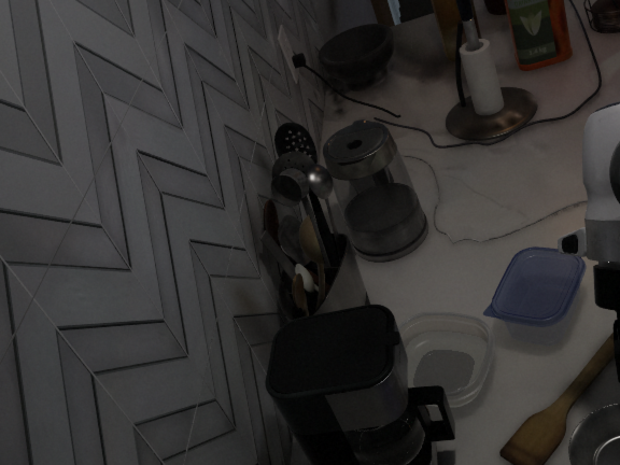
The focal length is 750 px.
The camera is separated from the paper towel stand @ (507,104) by 1.70 m.
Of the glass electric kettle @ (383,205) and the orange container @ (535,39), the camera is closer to the glass electric kettle.
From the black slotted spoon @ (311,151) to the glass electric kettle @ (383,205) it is 0.17 m.
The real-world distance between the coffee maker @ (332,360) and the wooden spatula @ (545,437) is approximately 0.34 m.
